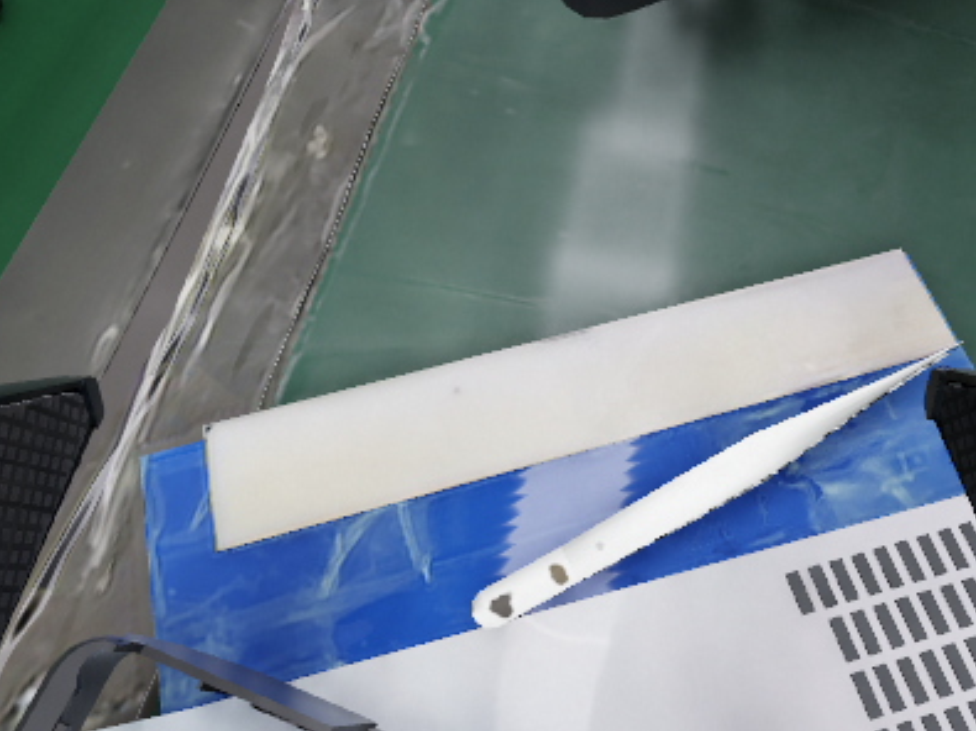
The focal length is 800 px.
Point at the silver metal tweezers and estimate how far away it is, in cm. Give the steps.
Location: (772, 448)
Opposite edges: (475, 619), (963, 341)
Span in pixels = √((963 − 475)² + (619 − 341)²) = 562 px
Physical span ≈ 13.4 cm
Distance from the camera = focal length × physical span / span in pixels = 800 × 13.4 / 562 = 19.1 cm
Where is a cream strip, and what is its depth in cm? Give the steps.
Location: (688, 356)
Opposite edges: (208, 489), (926, 293)
Span in pixels = √((926 − 208)² + (489 − 293)²) = 744 px
Physical span ≈ 19.2 cm
Distance from the camera = focal length × physical span / span in pixels = 800 × 19.2 / 744 = 20.6 cm
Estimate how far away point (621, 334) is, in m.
0.211
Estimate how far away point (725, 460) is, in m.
0.186
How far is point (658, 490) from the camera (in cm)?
18.5
